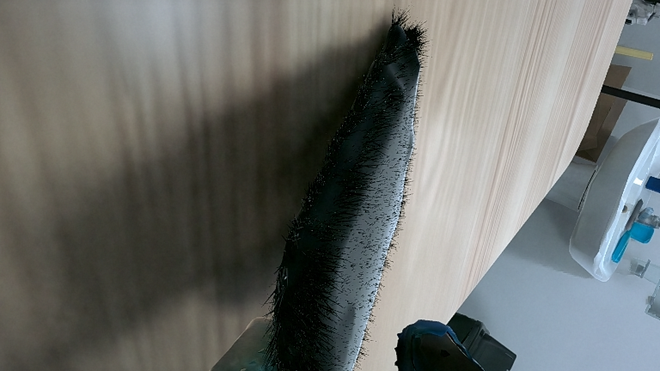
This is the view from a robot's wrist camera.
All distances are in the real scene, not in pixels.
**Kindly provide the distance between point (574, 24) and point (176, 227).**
About 27.6 centimetres apart.

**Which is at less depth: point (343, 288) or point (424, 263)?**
Point (343, 288) is the nearer one.

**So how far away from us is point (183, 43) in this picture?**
Approximately 9.4 centimetres.

